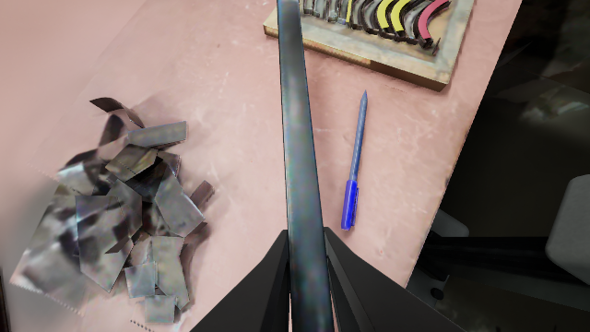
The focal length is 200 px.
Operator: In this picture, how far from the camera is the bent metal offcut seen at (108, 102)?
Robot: 221 mm
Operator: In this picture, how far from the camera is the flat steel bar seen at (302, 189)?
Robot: 114 mm
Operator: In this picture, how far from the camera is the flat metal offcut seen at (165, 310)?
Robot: 157 mm
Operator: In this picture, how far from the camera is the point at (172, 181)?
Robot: 181 mm
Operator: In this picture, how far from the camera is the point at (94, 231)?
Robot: 164 mm
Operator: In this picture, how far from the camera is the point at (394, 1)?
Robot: 257 mm
